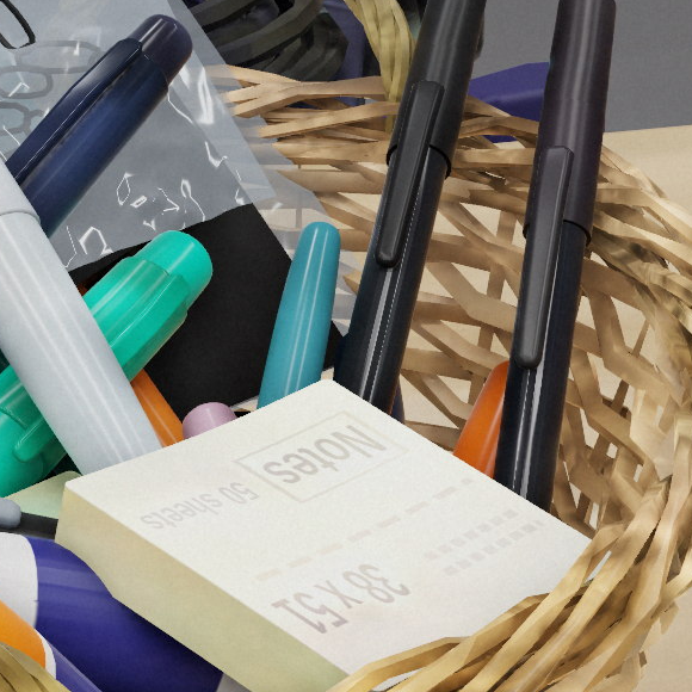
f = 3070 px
(1) How far does the grey marker @ x=43, y=295 lie from the point of view of this shot?
a) 38.9 centimeters
b) 80.8 centimeters
Solution: a)
(2) How far does the black pen @ x=551, y=314 lie from the point of view of this shot?
a) 25.5 centimeters
b) 40.9 centimeters
Solution: b)
(3) How far does the spot at pixel x=115, y=310 lie from the point of view of this shot?
a) 26.8 centimeters
b) 41.0 centimeters
Solution: b)
(4) How far does the spot at pixel x=427, y=553 lie from the point of view of this shot?
a) 36.4 centimeters
b) 52.0 centimeters
Solution: a)
(5) How far does the spot at pixel x=320, y=310 lie from the point of view of this shot?
a) 83.3 centimeters
b) 41.4 centimeters
Solution: b)
